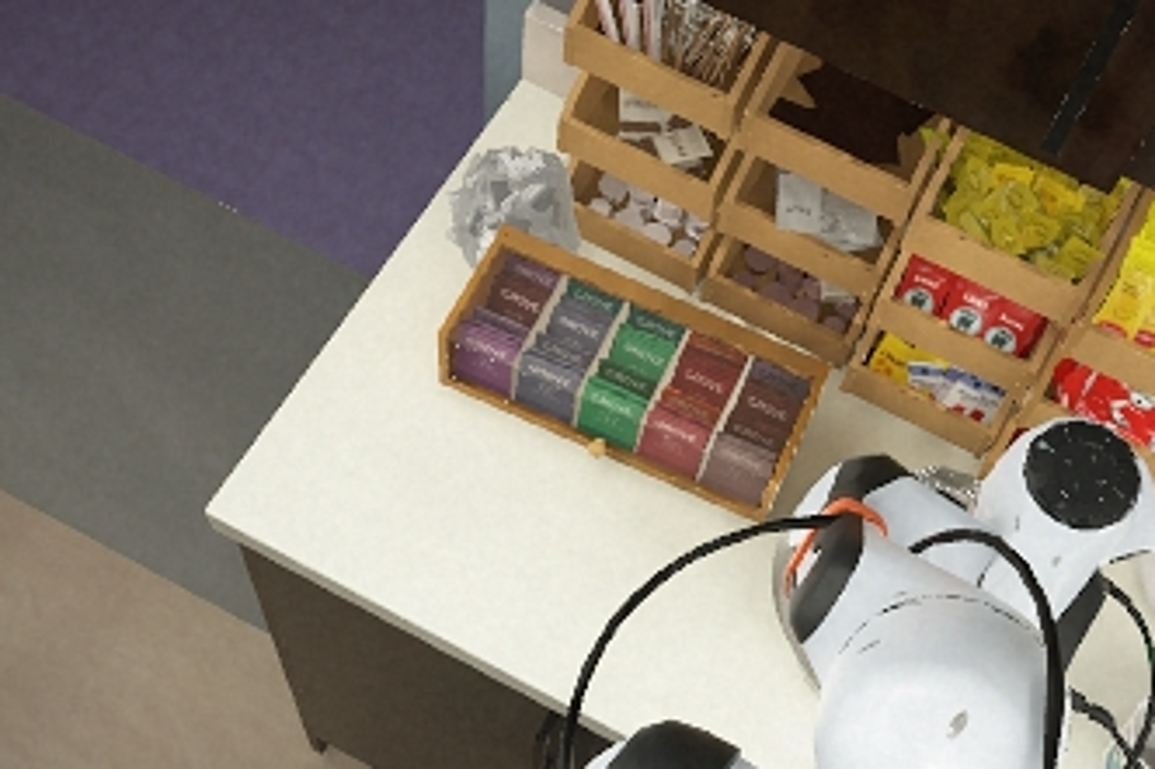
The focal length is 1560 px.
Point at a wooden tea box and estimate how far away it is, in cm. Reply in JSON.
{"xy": [666, 419], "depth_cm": 143.2}
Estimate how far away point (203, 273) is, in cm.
255.5
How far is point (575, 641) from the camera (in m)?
1.427
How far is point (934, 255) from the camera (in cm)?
133.7
